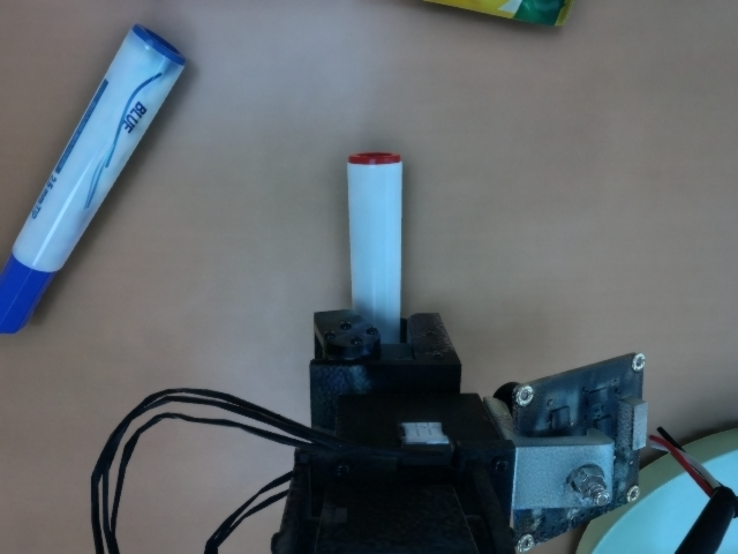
Estimate depth: the red capped pen at <364, 230>. I need it in cm. No need to be exact. Reply in plain English.
16 cm.

Does the spot at pixel <67, 477> lie farther from the camera than the spot at pixel <172, 27>?
Yes

How far is the spot at pixel <155, 244> from the red capped pen at <364, 230> (cm)? No need to be exact. Reply in plain English.
Somewhere around 9 cm.

Depth reading at the spot at pixel <8, 411> (cm)? No need to be exact. Reply in plain English.
Somewhere near 21 cm.

How far are the spot at pixel <67, 477> and the spot at pixel <717, 200> from each other (cm)? No need to be exact. Reply in plain English.
They're about 31 cm apart.

